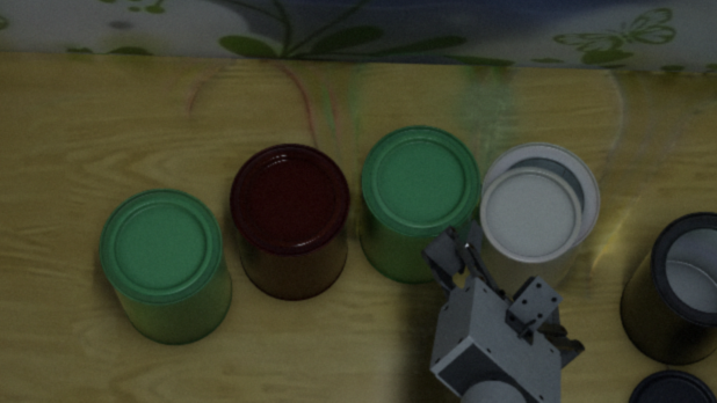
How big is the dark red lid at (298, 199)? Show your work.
Physical span: about 8.7 cm
Endpoints: (239, 199), (341, 199)
Apparent span = 341 - 239 = 102 px
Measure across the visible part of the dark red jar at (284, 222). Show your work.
Physical span: about 9.6 cm
Endpoints: (234, 222), (348, 222)
Apparent span = 348 - 234 = 114 px
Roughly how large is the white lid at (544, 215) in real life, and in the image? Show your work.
Physical span: about 8.8 cm
Endpoints: (479, 215), (582, 215)
Apparent span = 582 - 479 = 103 px
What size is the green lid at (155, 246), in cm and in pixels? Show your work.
Physical span: about 8.8 cm
Endpoints: (107, 246), (213, 246)
Apparent span = 213 - 107 = 106 px
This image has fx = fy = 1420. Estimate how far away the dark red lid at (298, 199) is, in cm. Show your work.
Depth = focal length * physical span / apparent span = 1420 * 8.7 / 102 = 121.1 cm
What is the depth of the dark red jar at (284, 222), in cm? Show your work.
Depth = focal length * physical span / apparent span = 1420 * 9.6 / 114 = 119.6 cm
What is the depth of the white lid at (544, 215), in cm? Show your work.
Depth = focal length * physical span / apparent span = 1420 * 8.8 / 103 = 121.3 cm
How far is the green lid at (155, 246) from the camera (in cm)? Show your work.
Depth = focal length * physical span / apparent span = 1420 * 8.8 / 106 = 117.9 cm
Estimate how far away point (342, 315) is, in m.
1.324
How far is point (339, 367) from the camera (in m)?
1.306
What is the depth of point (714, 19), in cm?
127.2
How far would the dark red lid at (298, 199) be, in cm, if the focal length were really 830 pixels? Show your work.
Depth = focal length * physical span / apparent span = 830 * 8.7 / 102 = 70.8 cm
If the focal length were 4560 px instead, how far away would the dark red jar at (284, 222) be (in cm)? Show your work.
Depth = focal length * physical span / apparent span = 4560 * 9.6 / 114 = 384.0 cm
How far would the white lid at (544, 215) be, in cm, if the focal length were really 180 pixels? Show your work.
Depth = focal length * physical span / apparent span = 180 * 8.8 / 103 = 15.4 cm
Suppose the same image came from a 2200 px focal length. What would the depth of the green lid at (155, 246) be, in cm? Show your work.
Depth = focal length * physical span / apparent span = 2200 * 8.8 / 106 = 182.6 cm
